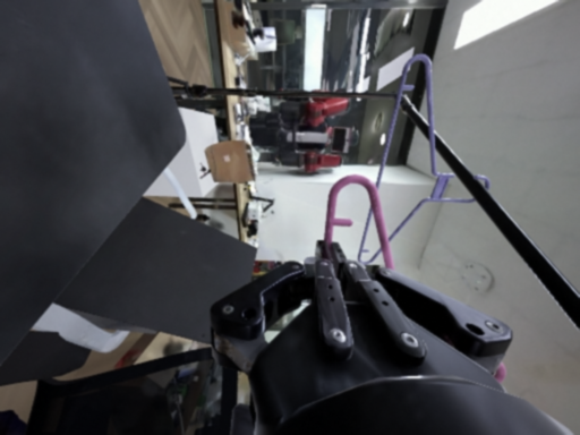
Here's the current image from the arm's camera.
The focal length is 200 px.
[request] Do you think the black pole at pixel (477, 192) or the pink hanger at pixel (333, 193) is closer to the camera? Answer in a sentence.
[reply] Of the black pole at pixel (477, 192) and the pink hanger at pixel (333, 193), nearest the camera position is the pink hanger.
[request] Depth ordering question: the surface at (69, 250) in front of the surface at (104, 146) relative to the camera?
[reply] Yes
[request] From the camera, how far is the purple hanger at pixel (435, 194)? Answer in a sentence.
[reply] From the viewpoint of this photo, the purple hanger at pixel (435, 194) is 37.8 cm away.
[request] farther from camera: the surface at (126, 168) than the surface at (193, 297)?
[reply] No
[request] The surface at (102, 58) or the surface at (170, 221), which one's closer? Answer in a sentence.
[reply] Comparing the surface at (170, 221) and the surface at (102, 58), the smaller distance from the camera belongs to the surface at (102, 58).
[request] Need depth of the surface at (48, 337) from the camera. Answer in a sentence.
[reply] The surface at (48, 337) has a depth from the camera of 41.8 cm.
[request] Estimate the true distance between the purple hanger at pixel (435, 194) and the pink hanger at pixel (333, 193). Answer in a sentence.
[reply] The actual distance between the purple hanger at pixel (435, 194) and the pink hanger at pixel (333, 193) is close to 33.0 cm.
